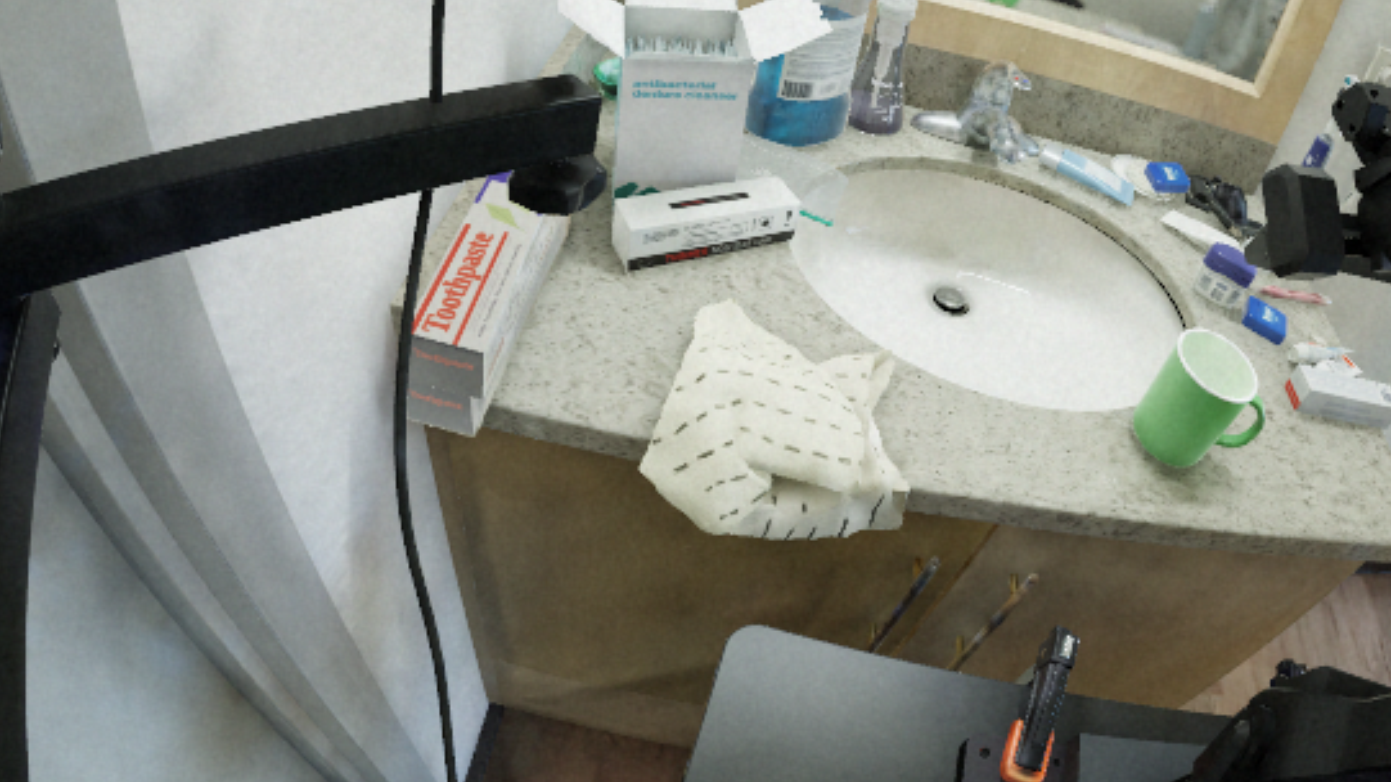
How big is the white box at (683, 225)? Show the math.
True size ≈ 16.0 cm
Edge pixels: (612, 237), (799, 206)
Size in the image = √((799 - 612)² + (237 - 206)²) = 190 px
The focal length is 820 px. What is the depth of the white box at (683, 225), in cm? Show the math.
Depth = focal length · true size / size in the image = 820 · 16.0 / 190 = 69.1 cm
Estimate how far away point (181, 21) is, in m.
0.26
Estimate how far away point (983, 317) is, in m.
0.87
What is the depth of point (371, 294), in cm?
48.5
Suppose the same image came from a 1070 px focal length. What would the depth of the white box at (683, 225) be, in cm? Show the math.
Depth = focal length · true size / size in the image = 1070 · 16.0 / 190 = 90.1 cm
